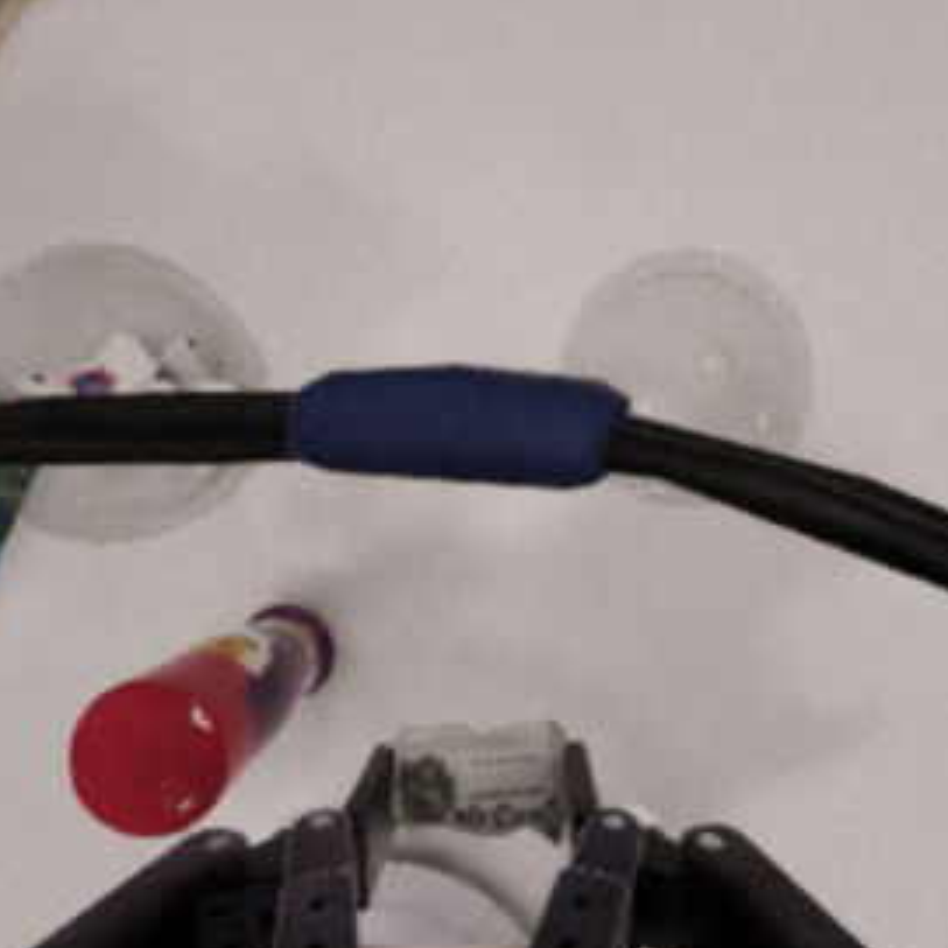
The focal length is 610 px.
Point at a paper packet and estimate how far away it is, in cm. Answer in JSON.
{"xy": [477, 778], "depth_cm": 15.8}
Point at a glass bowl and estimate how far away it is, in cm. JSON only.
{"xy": [29, 323], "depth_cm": 26.5}
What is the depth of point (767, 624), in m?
0.311
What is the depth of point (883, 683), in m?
0.313
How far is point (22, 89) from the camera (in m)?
0.296
